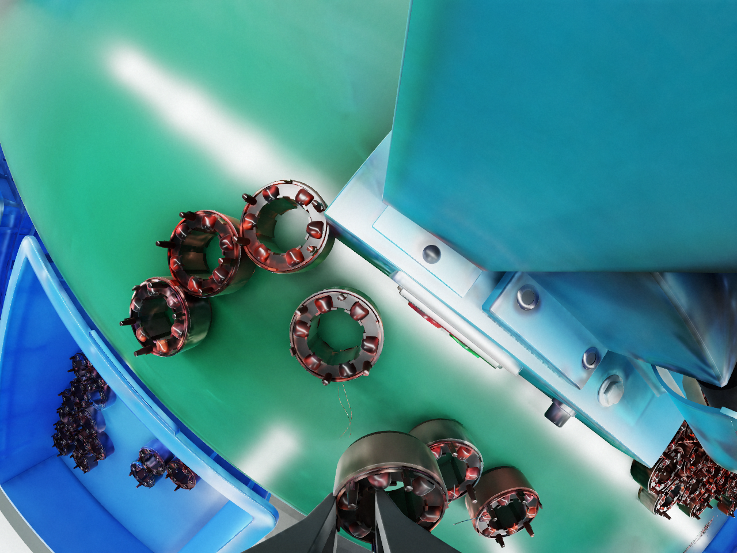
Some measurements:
Input: Work out how far pixel (581, 273) is from the camera's viewpoint. (Unit: millimetres)
Output: Approx. 80 millimetres
Input: Depth estimate for the wound stator @ (307, 348), please. (Unit: millimetres)
Output: Approx. 160 millimetres
Input: how far is the wound stator @ (307, 348) from pixel (547, 342) in real life
(Unit: millimetres)
Output: Approx. 115 millimetres
Input: At what distance from the camera does pixel (547, 342) appear? (Unit: millimetres)
Output: Approx. 117 millimetres
Input: So which is further, pixel (255, 519) or pixel (380, 148)?
Output: Pixel (255, 519)
Input: Camera-to-pixel (27, 321) range? (Unit: millimetres)
Output: Approx. 217 millimetres
